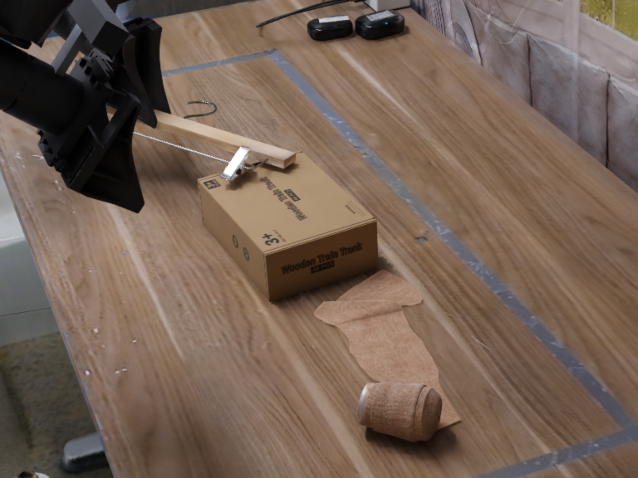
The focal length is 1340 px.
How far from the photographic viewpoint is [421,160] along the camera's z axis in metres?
1.792

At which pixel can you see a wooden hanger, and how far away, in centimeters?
[242,153], 162.9 centimeters

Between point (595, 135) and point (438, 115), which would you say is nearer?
point (595, 135)

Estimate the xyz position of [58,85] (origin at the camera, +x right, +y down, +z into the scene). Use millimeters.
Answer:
(-232, -137, 1199)

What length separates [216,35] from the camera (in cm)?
219.5

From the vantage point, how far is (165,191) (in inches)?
69.22

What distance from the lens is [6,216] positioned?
3044 mm

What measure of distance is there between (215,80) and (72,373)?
1.038 m

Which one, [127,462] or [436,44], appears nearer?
[127,462]

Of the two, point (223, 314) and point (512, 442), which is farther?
point (223, 314)

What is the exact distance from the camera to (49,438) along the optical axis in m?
2.680

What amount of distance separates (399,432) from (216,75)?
916mm

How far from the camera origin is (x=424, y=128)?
1.872m

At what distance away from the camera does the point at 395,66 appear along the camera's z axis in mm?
2052

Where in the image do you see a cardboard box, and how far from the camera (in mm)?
(288, 254), 1503 mm

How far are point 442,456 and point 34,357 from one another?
1.791 m

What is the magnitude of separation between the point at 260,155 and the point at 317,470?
0.500 metres

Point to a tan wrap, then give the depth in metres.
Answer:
(378, 311), 1.490 metres

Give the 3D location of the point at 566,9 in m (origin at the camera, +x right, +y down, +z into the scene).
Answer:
(0.326, -0.303, 1.774)

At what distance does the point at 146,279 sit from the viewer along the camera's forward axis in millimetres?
1580
